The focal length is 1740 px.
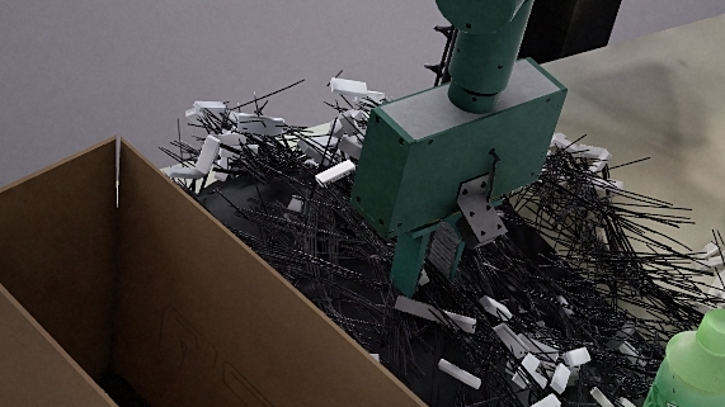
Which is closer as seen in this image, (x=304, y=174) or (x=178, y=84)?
(x=304, y=174)

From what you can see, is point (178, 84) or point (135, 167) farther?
point (178, 84)

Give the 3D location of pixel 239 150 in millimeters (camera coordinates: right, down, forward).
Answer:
(-104, -45, 1476)

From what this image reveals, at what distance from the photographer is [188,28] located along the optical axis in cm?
312.9

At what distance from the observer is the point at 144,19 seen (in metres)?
3.125

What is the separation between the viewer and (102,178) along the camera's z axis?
4.150 ft

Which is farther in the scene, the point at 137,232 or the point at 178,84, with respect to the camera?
the point at 178,84

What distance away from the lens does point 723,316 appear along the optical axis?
4.246 feet

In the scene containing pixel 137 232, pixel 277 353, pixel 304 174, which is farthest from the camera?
pixel 304 174

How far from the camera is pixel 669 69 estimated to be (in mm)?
1934

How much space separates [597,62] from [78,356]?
30.54 inches

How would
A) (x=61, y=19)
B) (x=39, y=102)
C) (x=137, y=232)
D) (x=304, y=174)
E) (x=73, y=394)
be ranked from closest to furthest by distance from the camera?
(x=73, y=394)
(x=137, y=232)
(x=304, y=174)
(x=39, y=102)
(x=61, y=19)

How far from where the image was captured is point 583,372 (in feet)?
4.794

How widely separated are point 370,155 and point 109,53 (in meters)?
1.884

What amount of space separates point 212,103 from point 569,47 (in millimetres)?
574

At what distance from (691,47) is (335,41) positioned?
1282 mm

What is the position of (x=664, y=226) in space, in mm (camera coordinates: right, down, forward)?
(298, 22, 1716)

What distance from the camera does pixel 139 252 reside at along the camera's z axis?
129.9cm

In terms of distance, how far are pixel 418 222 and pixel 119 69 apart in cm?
183.6

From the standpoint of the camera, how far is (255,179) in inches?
58.73

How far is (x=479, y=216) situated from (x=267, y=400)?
201 millimetres

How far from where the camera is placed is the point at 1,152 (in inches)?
109.33

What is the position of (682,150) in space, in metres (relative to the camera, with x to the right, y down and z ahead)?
(0.335, -0.056, 1.820)
